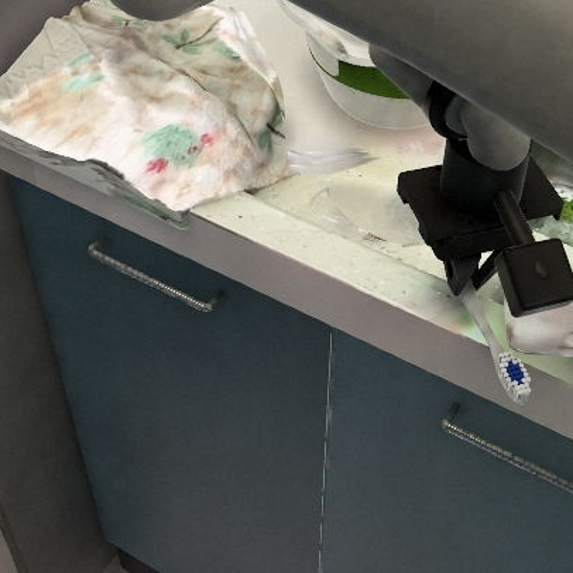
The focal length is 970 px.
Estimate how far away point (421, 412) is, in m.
0.876
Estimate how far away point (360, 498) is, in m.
1.028
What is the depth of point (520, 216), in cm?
62.8
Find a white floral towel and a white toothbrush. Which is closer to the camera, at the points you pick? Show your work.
White floral towel: pixel (71, 115), depth ≈ 85.2 cm
White toothbrush: pixel (513, 384), depth ≈ 67.2 cm
Depths: 67.2 < 85.2
Closer: white toothbrush
